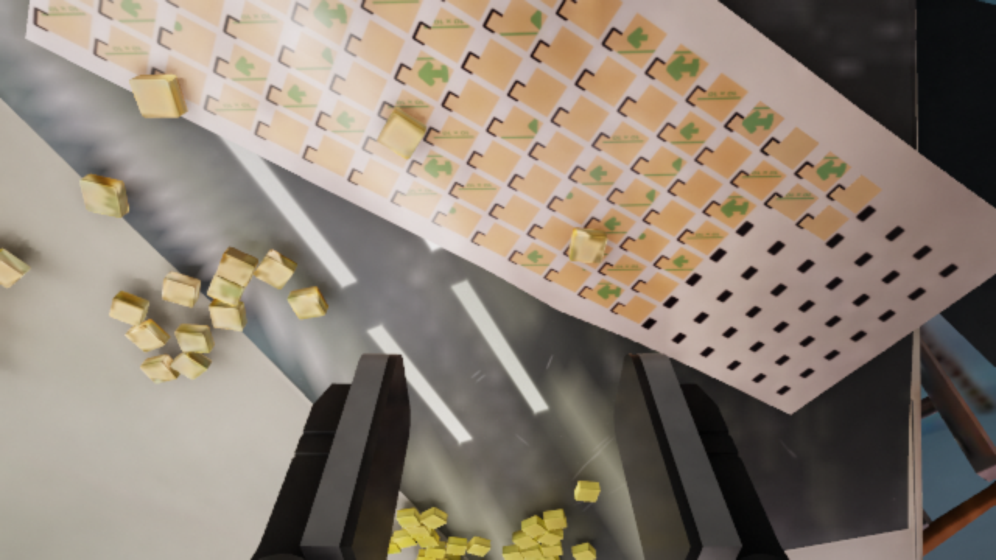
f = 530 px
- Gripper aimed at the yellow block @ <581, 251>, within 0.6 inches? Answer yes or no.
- no
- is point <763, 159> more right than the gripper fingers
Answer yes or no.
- yes
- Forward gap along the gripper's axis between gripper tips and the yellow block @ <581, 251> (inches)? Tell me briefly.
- Estimated 3.1 inches.
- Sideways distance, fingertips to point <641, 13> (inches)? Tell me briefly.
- 1.3 inches to the right, approximately.
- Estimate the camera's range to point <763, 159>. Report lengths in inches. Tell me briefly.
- Somewhere near 6.3 inches.
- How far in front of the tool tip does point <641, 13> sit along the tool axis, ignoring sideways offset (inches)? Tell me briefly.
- Looks like 3.3 inches.
